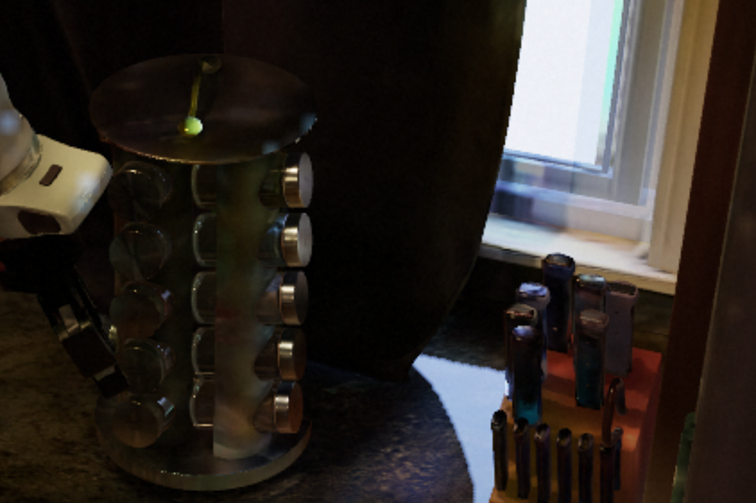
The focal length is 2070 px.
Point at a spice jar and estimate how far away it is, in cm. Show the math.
Position in the image: (287, 176)
Edge pixels: (285, 154), (285, 207)
Span in pixels = 207 - 154 = 53 px
Physical span ≈ 4.3 cm
Depth = focal length * physical span / span in pixels = 2070 * 4.3 / 53 = 167.9 cm
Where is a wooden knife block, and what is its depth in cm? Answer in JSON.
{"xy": [547, 460], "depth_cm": 156.6}
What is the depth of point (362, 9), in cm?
189.5
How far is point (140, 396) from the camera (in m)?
1.775
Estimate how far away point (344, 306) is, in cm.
198.7
